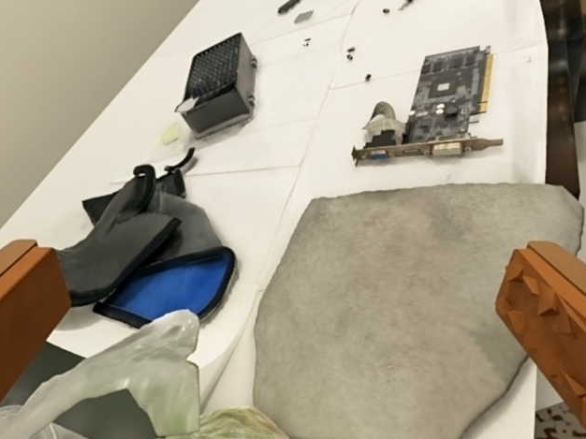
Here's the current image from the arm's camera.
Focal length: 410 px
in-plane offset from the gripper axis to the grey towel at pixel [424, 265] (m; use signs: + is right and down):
(0.106, 0.111)
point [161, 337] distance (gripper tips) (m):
0.200
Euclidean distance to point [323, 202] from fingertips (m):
0.309
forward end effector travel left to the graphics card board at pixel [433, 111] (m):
0.360
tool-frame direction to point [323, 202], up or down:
down
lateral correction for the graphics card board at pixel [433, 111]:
right
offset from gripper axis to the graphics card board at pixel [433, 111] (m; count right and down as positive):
(0.153, 0.036)
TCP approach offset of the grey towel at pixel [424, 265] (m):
0.193
